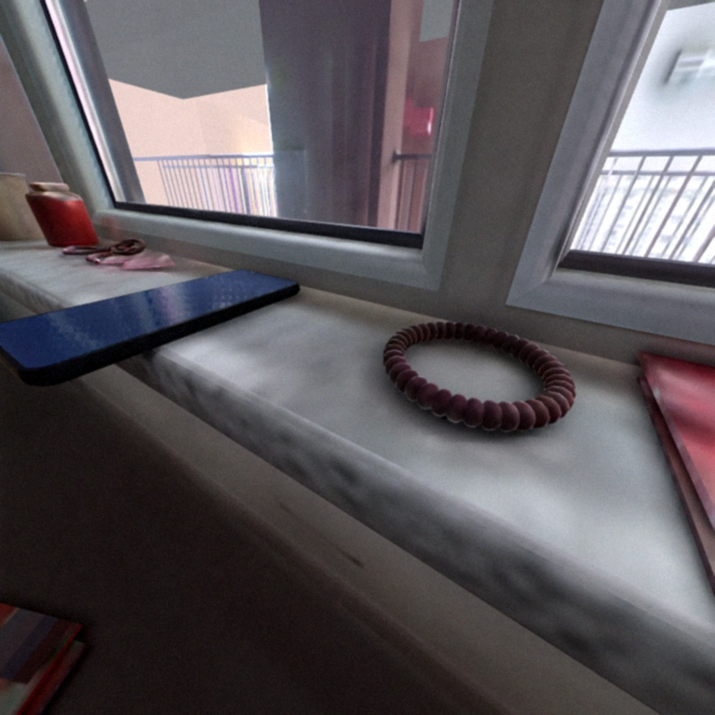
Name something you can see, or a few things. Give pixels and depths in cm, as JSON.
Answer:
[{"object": "window", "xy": [525, 111], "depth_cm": 13.0}, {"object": "brown cord", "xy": [125, 248], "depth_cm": 30.9}, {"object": "blue phone", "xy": [209, 304], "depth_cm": 17.6}, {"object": "small red jar", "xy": [63, 225], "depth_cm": 33.8}, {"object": "brown bead bracelet", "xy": [559, 386], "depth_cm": 11.0}]

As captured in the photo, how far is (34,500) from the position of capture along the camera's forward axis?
24.5 cm

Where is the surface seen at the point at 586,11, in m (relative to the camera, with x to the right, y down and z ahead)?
(0.090, -0.137, 0.110)

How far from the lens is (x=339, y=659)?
0.553 ft

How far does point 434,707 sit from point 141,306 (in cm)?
28.5

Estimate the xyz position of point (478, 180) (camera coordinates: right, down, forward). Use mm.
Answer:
(66, -96, 150)

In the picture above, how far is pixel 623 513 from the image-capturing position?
0.077 metres

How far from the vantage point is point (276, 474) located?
7.39 inches

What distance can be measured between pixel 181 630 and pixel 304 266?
268 mm

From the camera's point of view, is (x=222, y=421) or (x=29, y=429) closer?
(x=222, y=421)

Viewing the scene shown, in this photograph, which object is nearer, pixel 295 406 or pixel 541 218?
pixel 295 406

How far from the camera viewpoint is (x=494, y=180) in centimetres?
14.7

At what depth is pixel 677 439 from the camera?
94mm

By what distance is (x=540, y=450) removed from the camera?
0.096m

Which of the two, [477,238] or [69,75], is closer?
[477,238]

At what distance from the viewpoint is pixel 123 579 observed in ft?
0.651

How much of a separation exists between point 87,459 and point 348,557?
289 millimetres

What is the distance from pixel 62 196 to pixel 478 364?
493 mm
